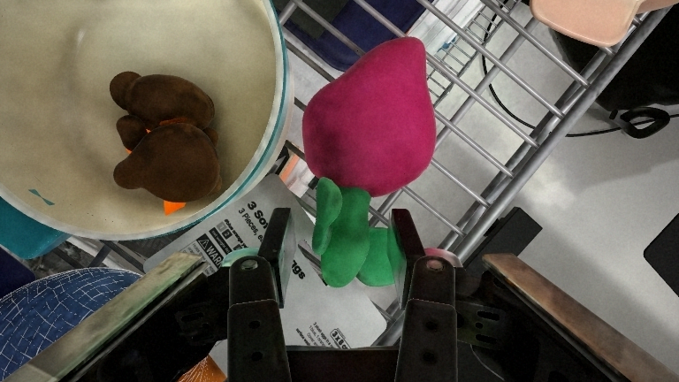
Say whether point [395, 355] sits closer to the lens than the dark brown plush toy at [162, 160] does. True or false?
True.
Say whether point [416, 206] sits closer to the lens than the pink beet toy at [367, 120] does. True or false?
False.
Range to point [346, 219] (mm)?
162 millimeters.
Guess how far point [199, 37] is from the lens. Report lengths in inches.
7.5 inches.
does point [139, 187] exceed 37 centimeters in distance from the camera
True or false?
False.
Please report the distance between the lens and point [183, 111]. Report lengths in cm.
17.0 centimeters.
